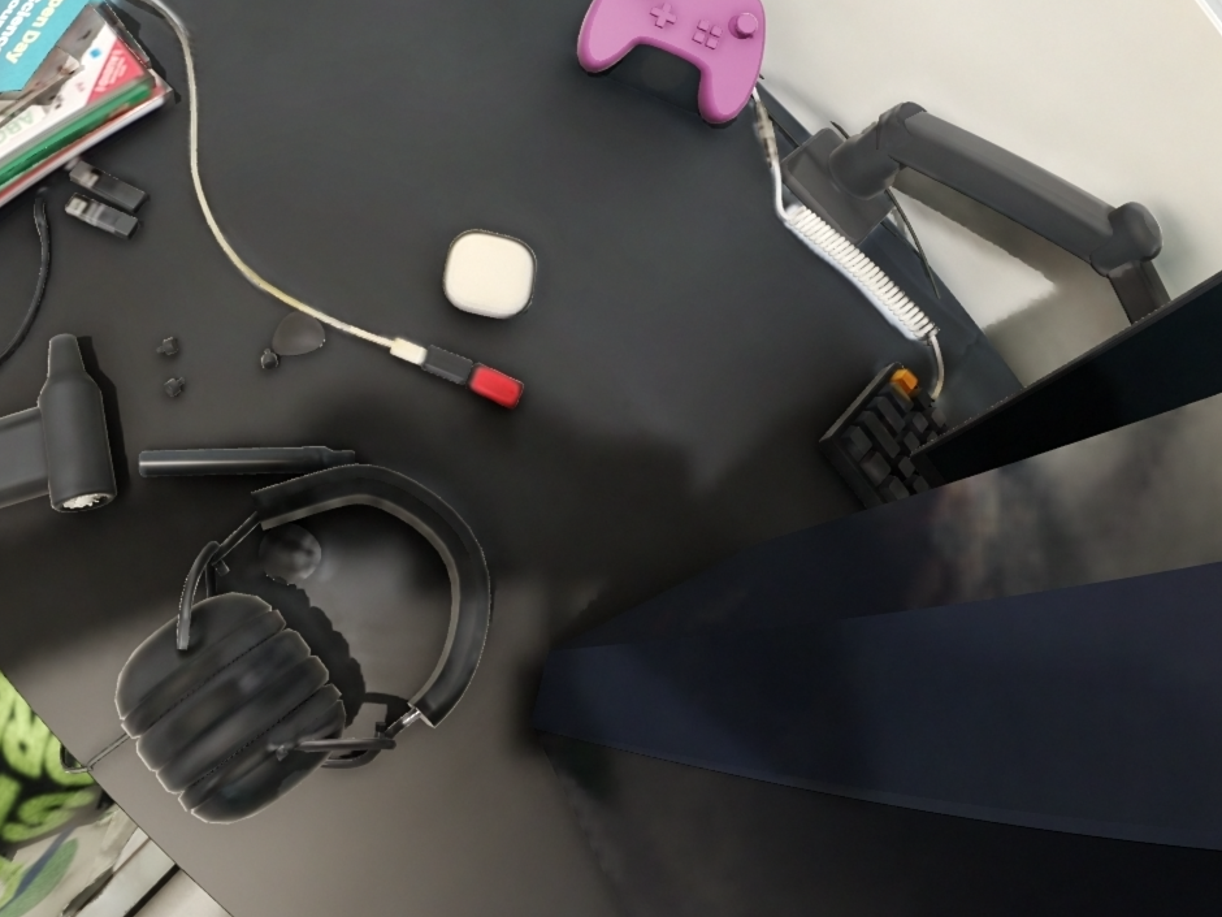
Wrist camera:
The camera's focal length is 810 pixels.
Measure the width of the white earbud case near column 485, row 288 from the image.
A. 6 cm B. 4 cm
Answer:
A.
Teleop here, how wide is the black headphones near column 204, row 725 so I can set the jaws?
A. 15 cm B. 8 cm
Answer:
A.
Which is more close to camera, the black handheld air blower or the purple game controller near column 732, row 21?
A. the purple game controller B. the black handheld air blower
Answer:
B.
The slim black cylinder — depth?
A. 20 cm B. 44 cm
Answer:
B.
